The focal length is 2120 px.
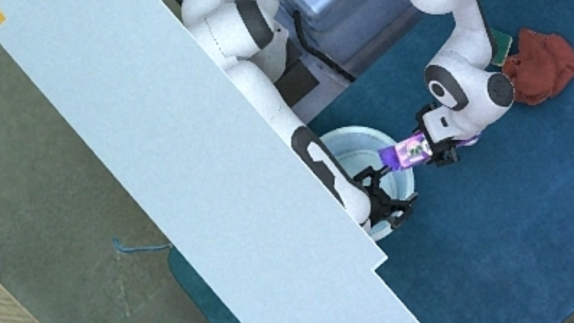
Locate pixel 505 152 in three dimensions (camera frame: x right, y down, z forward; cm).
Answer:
(48.0, -2.1, 466.0)

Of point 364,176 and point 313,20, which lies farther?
point 313,20

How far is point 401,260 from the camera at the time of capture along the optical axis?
4.668m

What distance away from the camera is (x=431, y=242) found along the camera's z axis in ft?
15.298

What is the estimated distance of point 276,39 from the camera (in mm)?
4649

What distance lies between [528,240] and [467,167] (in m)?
0.207

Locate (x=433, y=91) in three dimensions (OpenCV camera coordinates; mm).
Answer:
(294, -140, 4260)

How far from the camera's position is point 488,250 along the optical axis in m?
4.644

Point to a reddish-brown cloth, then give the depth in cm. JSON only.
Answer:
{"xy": [540, 77], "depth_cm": 462.7}

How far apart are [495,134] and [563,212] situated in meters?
0.227

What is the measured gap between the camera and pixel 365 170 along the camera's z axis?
440.0 centimetres

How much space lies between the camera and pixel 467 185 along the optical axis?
4664 mm

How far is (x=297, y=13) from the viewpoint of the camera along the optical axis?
477.2 cm

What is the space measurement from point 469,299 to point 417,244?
0.166 m

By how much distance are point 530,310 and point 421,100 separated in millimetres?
522

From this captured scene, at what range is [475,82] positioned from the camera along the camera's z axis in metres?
4.214
